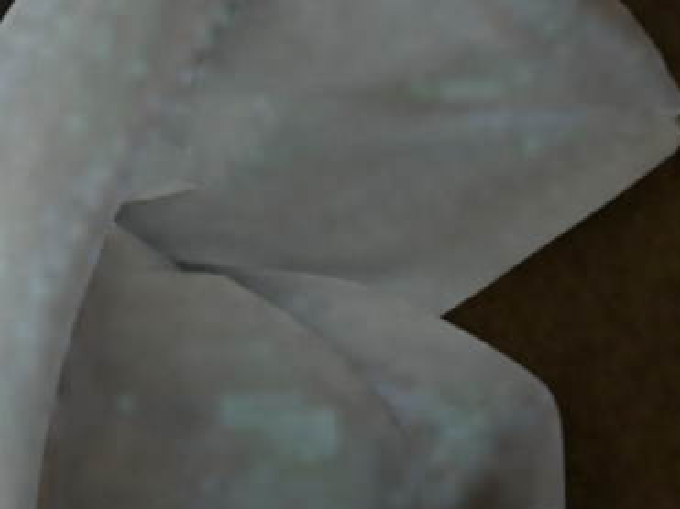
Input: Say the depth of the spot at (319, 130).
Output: 8.7 cm.
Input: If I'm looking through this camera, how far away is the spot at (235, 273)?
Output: 9.9 cm.
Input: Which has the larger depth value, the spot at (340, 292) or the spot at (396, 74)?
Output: The spot at (340, 292).
